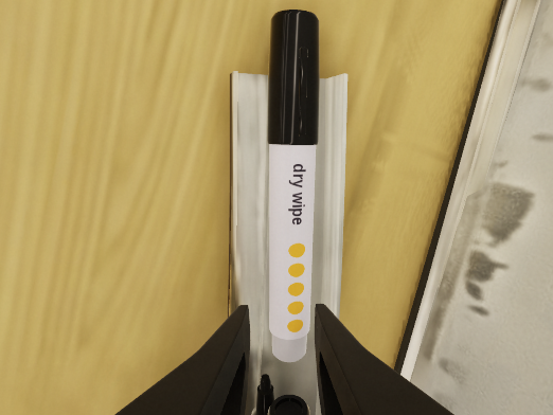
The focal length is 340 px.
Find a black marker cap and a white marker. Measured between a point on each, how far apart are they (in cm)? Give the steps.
Black marker cap: pixel (300, 46), depth ≈ 10.6 cm
White marker: pixel (295, 190), depth ≈ 11.7 cm
Offset across the image ≈ 4.4 cm
Depth offset = 11.7 - 10.6 = 1.1 cm
Distance = sqrt(offset across the image^2 + depth offset^2) = sqrt(4.4^2 + 1.1^2) = 4.5 cm
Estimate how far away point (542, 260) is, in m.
0.124
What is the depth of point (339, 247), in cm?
13.3
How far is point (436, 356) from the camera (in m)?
0.157
